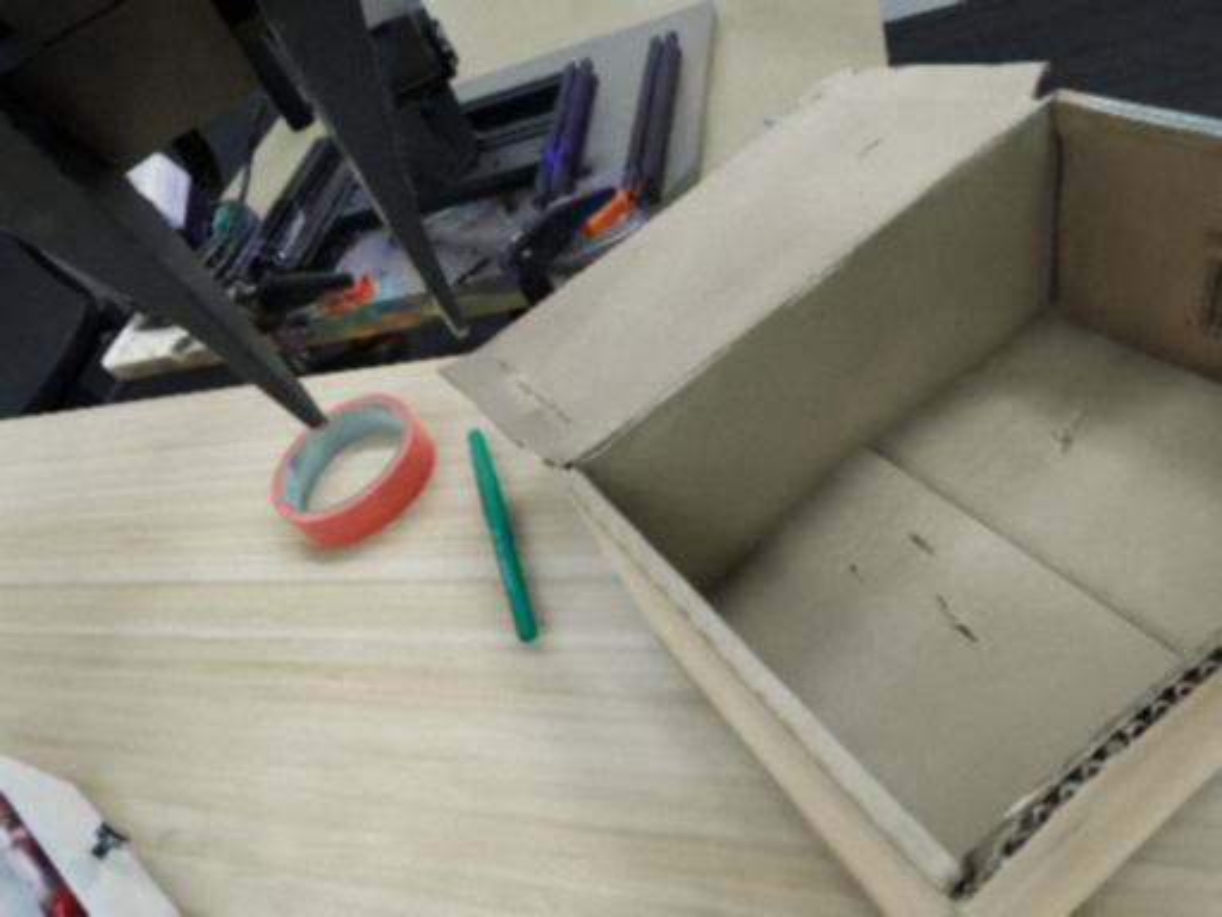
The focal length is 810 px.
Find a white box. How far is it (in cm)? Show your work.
Location: (53, 803)
Edge pixels: (52, 862), (110, 821)
Size in the image = √((110 - 52)² + (862 - 821)²) = 71 px
Physical size ≈ 2.9 cm
Depth = focal length × physical size / size in the image = 810 × 2.9 / 71 = 33.1 cm
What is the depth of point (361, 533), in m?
0.432
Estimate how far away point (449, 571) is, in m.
0.399
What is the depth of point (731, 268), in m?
0.309
